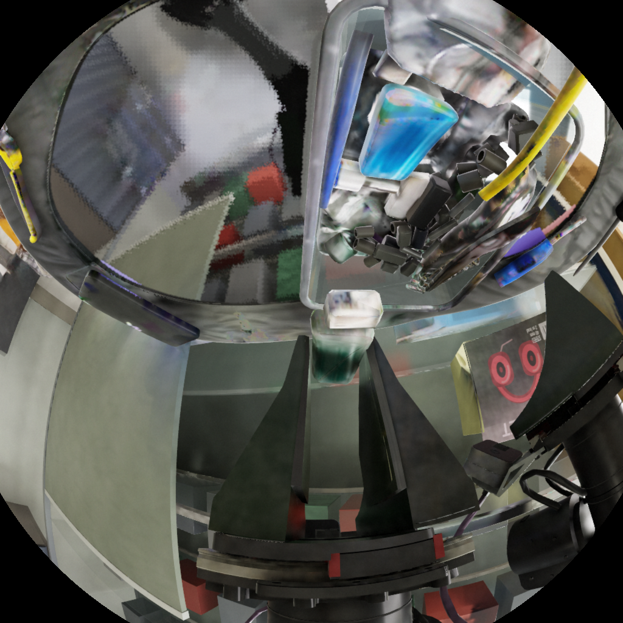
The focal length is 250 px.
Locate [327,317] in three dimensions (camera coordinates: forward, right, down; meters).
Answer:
(0.078, 0.005, 0.002)

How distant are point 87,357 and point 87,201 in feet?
2.160

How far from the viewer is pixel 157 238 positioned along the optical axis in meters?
0.158

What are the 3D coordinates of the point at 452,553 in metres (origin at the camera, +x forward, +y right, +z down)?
(0.038, 0.040, 0.069)

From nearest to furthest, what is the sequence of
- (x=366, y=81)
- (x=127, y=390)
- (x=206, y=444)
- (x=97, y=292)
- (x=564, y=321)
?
(x=366, y=81) → (x=564, y=321) → (x=97, y=292) → (x=127, y=390) → (x=206, y=444)

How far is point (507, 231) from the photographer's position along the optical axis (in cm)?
8.3

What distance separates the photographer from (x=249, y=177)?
126mm

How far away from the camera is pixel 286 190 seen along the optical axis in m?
0.136

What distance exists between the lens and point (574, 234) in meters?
0.137

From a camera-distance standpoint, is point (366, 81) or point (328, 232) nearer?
point (366, 81)

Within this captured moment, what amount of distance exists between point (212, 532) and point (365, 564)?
2.070 feet

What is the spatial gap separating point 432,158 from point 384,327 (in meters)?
0.210

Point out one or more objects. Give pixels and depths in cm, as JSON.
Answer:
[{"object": "green container", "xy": [334, 334], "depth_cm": 8.5}, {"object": "blue handled screwdriver", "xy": [519, 266], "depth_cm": 17.2}, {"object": "shiny blue block", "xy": [398, 140], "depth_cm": 8.0}, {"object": "black phone", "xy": [94, 281], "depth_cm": 17.4}]

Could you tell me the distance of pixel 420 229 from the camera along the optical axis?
0.122 metres

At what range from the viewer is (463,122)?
3.16 inches

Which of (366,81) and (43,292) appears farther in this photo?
(43,292)

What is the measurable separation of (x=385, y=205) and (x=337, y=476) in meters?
0.648

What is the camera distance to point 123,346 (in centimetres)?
45.4
